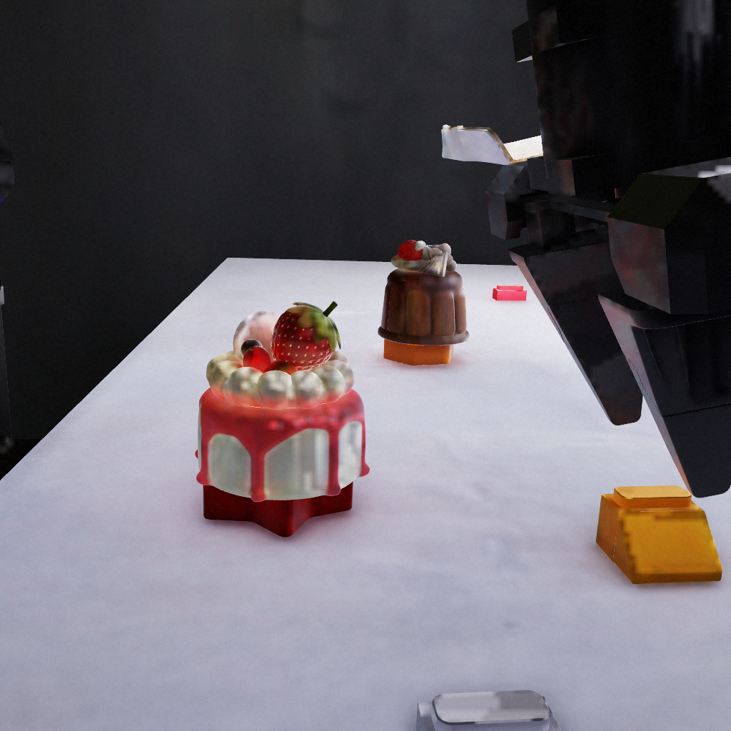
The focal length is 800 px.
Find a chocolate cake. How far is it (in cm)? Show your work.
Location: (423, 275)
Endpoints: (384, 289), (465, 297)
Apparent size = sqrt((465 - 384)^2 + (297 - 289)^2) = 81 px
Real size ≈ 5.5 cm
Distance from the camera = focal length * real size / apparent size = 800 * 5.5 / 81 = 54.3 cm
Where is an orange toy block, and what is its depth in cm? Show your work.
Location: (657, 515)
Endpoints: (596, 536), (710, 532)
Apparent size = sqrt((710 - 596)^2 + (536 - 532)^2) = 114 px
Real size ≈ 3.9 cm
Distance from the camera = focal length * real size / apparent size = 800 * 3.9 / 114 = 27.4 cm
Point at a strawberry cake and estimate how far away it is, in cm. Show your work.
Location: (300, 414)
Endpoints: (199, 409), (358, 395)
Apparent size = sqrt((358 - 199)^2 + (409 - 395)^2) = 160 px
Real size ≈ 6.1 cm
Distance from the camera = focal length * real size / apparent size = 800 * 6.1 / 160 = 30.5 cm
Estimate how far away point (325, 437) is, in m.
0.289
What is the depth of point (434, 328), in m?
0.535
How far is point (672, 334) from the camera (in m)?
0.211
